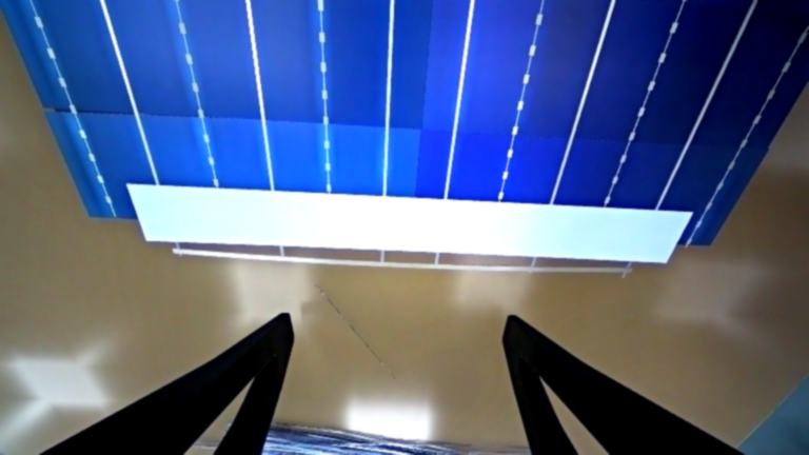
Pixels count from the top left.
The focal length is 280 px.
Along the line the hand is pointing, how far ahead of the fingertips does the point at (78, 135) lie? Only counting the approach direction, the point at (78, 135) is forward of the fingertip plane by 6 millimetres.
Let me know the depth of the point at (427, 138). The distance from the camera to the point at (427, 138) comes out to 86 millimetres.
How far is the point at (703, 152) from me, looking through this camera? The camera sees the point at (703, 152) at a depth of 89 millimetres.
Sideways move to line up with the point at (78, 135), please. The left/right displacement of the point at (78, 135) relative to the tool tip is 95 millimetres to the left.
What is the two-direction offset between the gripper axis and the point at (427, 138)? The lateral and vertical move bringing the gripper in line with the point at (427, 138) is 9 millimetres to the right and 70 millimetres up.
